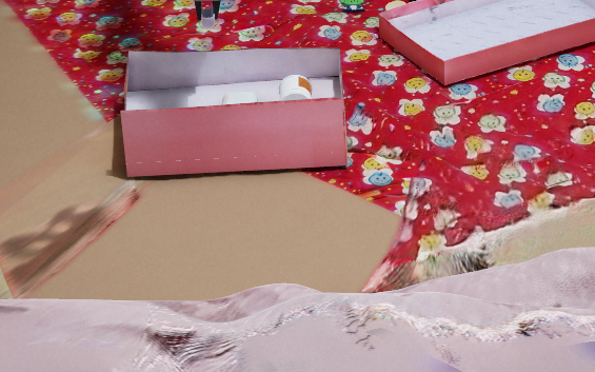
- How far into the scene is the surface at (288,27), counting from the camera? Answer in a sentence.
- Relative to the camera, the surface at (288,27) sits at a depth of 3.50 m.
- Tell me the distance from the viewpoint to the pink box located at (205,134). Answer in a sentence.
- The distance between the lens and the pink box located at (205,134) is 3.17 m.
- Find the distance between the surface at (257,304) and the camera. Answer in a sentence.
- Seen from the camera, the surface at (257,304) lies at a depth of 2.79 m.
- Let me know the depth of the surface at (288,59). Answer in a sentence.
- The image puts the surface at (288,59) at a depth of 3.30 m.
- How far off is the surface at (402,246) from whoever took this picture? Tell me briefly.
- The depth at the surface at (402,246) is 3.06 m.
- Guess how far the surface at (146,164) is from the lens. Answer in a sentence.
- From the viewpoint of this photo, the surface at (146,164) is 3.19 m away.
- Looking at this photo, what's the depth of the surface at (432,191)? Answer in a sentence.
- The z-distance from the camera to the surface at (432,191) is 3.15 m.
